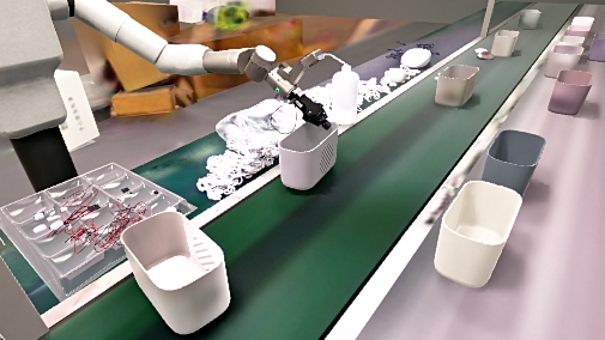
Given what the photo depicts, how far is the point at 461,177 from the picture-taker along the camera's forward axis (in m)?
1.01

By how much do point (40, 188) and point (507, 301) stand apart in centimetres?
125.8

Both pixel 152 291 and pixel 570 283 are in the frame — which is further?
pixel 570 283

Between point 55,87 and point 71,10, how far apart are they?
8.73 inches

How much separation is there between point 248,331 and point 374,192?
0.50m

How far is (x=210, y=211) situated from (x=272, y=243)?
0.658 ft

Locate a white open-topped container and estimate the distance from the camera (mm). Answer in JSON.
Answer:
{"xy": [153, 252], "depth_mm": 715}

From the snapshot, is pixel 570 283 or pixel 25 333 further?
pixel 570 283

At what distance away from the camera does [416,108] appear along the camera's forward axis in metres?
1.47

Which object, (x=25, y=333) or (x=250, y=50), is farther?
(x=250, y=50)

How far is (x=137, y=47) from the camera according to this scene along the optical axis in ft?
3.54

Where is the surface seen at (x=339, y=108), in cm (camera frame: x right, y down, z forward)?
(13.2, -21.9, 130.5)

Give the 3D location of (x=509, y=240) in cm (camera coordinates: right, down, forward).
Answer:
(44.6, 15.2, 78.6)

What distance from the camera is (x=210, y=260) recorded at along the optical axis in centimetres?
65.8

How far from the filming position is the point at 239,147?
3.299 feet

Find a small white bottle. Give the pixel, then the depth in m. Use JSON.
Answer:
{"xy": [343, 98], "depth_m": 1.283}

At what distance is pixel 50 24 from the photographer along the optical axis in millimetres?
942

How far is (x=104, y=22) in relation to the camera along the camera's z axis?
103.6 centimetres

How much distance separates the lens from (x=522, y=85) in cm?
168.7
